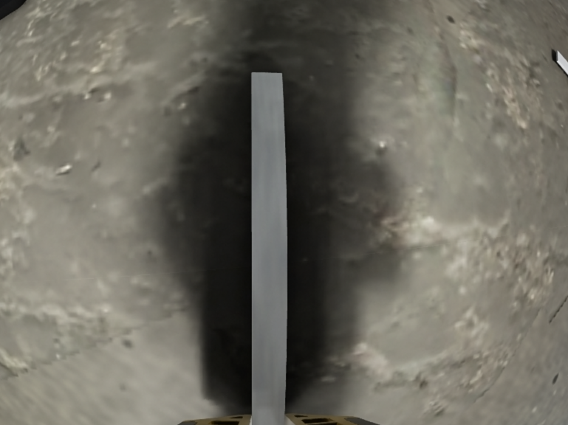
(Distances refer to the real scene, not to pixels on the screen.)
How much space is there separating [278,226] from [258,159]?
0.029 metres

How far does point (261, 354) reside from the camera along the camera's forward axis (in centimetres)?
11.6

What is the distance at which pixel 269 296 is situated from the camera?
0.120 metres

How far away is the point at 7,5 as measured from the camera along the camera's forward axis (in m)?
0.115

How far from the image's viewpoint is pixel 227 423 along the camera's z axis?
99 millimetres

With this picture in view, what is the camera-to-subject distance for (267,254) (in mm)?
122

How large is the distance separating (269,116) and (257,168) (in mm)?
25

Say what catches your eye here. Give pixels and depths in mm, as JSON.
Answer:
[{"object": "straight strip", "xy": [272, 238], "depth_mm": 124}]

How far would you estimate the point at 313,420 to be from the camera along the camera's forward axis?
10.3cm

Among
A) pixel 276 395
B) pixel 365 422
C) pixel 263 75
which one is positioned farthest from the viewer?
pixel 263 75

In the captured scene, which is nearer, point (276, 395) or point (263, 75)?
point (276, 395)

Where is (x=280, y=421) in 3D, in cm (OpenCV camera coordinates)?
(0.1, 9.0, 11.2)

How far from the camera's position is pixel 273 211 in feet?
0.411

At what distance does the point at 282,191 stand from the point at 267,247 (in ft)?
0.078

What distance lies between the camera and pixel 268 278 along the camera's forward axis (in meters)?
0.121

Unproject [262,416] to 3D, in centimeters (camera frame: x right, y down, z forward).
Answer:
(-0.7, 8.7, 11.2)

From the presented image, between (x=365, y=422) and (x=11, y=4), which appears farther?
(x=11, y=4)
